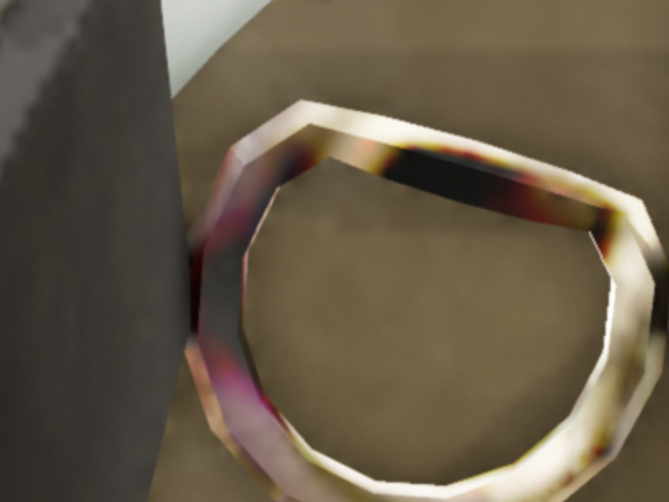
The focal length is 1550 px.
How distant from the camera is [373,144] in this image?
3.17 inches

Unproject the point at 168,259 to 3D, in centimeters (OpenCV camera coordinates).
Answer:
(-0.8, 0.0, 7.7)

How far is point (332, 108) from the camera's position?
82 mm

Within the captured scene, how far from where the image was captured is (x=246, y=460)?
0.084 m

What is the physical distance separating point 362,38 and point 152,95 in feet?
0.177

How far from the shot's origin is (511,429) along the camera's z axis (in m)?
0.121

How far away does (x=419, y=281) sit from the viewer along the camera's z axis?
0.123 metres

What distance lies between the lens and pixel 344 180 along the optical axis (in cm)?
12.4

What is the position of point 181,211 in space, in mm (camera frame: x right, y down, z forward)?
(-8, -2, 81)

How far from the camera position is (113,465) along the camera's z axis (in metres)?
0.063

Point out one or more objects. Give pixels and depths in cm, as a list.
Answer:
- metal ring (617, 245): 8.1 cm

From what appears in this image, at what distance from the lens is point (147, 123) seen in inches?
2.83
